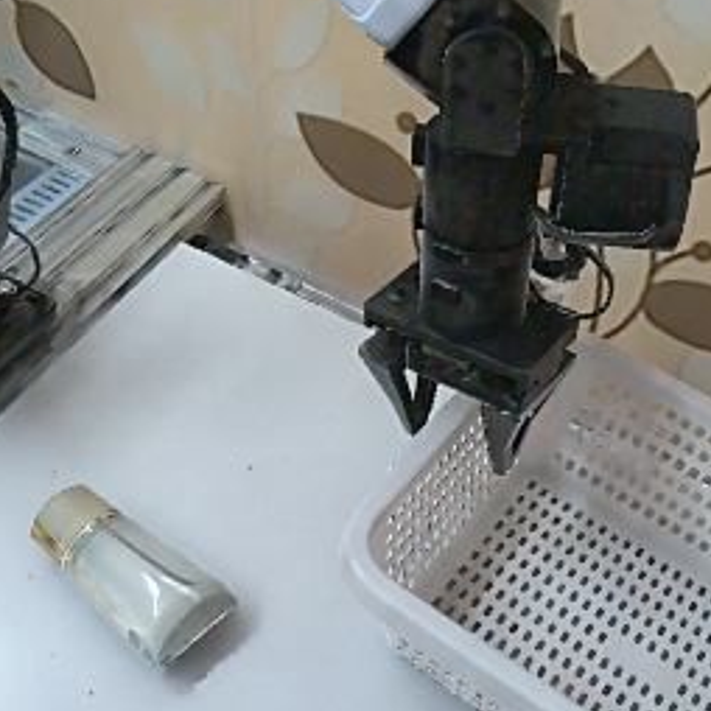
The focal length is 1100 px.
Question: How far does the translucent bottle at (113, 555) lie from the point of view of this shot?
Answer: ~608 millimetres

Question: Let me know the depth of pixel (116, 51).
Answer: ~898 millimetres

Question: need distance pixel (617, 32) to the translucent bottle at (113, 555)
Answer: ~446 millimetres

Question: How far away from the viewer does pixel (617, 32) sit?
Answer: ~708 millimetres

